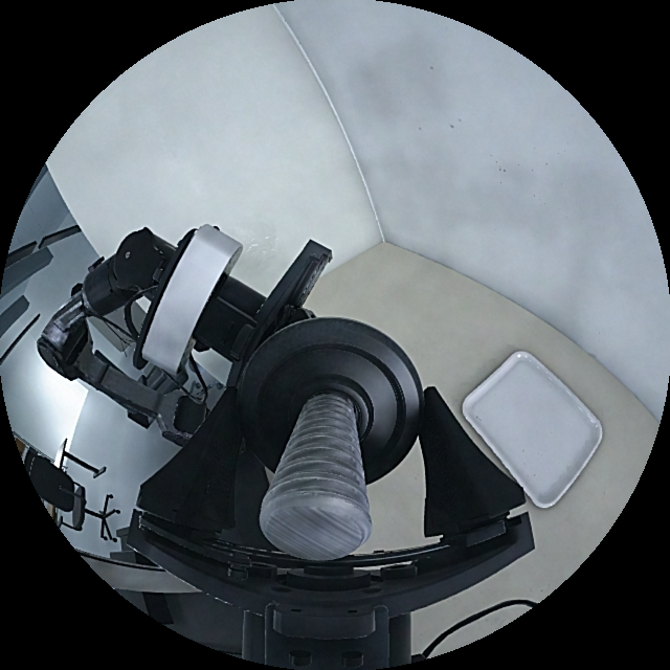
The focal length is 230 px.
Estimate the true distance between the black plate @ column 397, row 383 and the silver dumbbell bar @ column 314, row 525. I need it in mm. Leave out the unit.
76
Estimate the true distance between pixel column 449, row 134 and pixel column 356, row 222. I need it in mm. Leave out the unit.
502
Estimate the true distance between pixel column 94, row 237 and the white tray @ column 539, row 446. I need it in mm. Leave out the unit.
1227
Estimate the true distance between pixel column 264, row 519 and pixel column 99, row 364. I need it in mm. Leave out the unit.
436
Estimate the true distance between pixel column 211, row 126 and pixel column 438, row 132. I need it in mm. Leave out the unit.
611
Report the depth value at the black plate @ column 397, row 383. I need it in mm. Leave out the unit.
101
